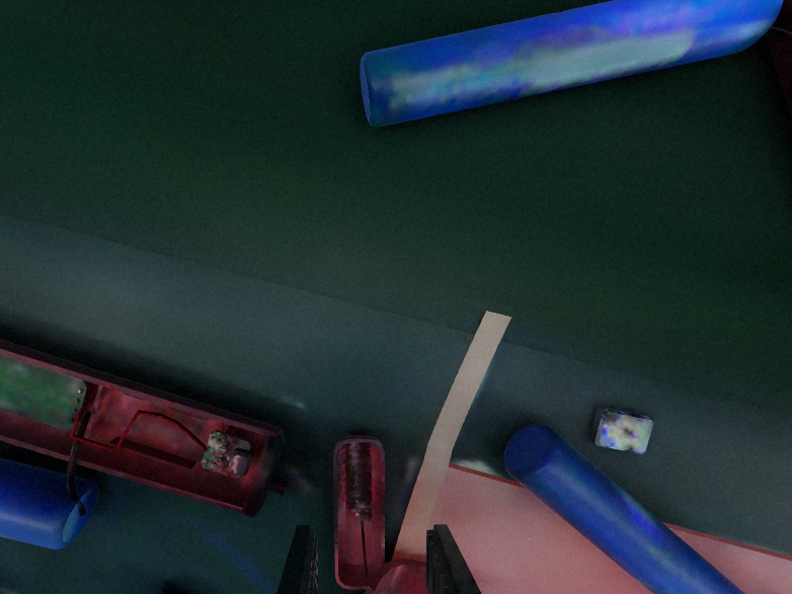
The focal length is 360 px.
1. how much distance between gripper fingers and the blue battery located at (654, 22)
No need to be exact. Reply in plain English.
The gap from the gripper tips to the blue battery located at (654, 22) is around 21cm.
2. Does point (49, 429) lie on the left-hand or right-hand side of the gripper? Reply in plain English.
To line up with point (49, 429), the gripper must shift left.
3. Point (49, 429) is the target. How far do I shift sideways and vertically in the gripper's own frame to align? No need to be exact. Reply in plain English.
In the gripper's own frame, pointing the fingers straight at point (49, 429) calls for a shift of 13cm left and 4cm up.
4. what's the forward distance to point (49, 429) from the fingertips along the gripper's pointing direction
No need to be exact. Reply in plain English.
The fingertips would come level with point (49, 429) after a forward move of 2cm.
